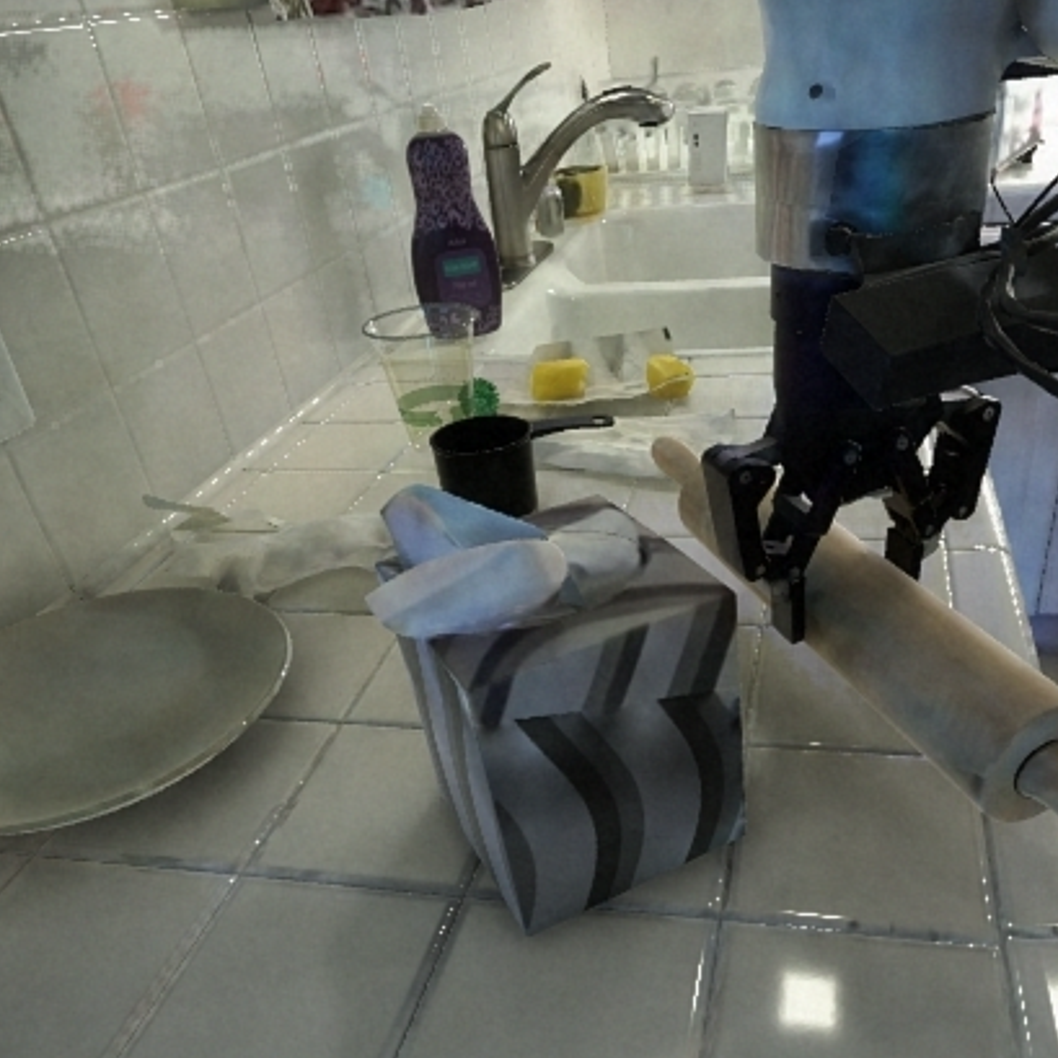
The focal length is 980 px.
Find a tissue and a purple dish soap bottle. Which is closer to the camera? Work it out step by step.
Tissue: pixel (485, 583), depth ≈ 33.2 cm
Purple dish soap bottle: pixel (448, 254), depth ≈ 108.1 cm
Comparison: 33.2 < 108.1
Answer: tissue
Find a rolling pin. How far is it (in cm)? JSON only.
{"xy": [973, 735], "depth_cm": 37.8}
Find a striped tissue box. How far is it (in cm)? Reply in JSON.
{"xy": [580, 761], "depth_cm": 37.0}
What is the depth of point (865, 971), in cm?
37.8
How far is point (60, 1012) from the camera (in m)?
0.396
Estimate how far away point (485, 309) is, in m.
1.123
